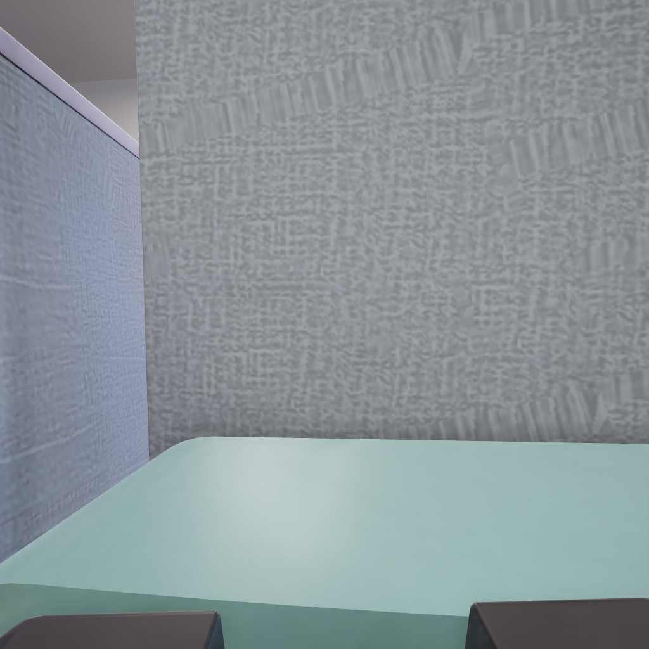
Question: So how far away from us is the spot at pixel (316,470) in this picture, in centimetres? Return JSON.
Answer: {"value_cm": 14.2}

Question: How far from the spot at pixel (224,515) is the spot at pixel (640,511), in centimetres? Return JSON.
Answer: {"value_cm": 10.0}

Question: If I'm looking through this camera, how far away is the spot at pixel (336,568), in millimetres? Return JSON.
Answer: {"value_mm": 90}

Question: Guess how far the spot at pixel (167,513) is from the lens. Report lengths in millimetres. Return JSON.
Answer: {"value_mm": 115}

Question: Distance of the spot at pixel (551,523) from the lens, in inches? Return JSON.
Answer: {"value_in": 4.2}

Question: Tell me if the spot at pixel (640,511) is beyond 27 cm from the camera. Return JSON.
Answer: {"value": false}

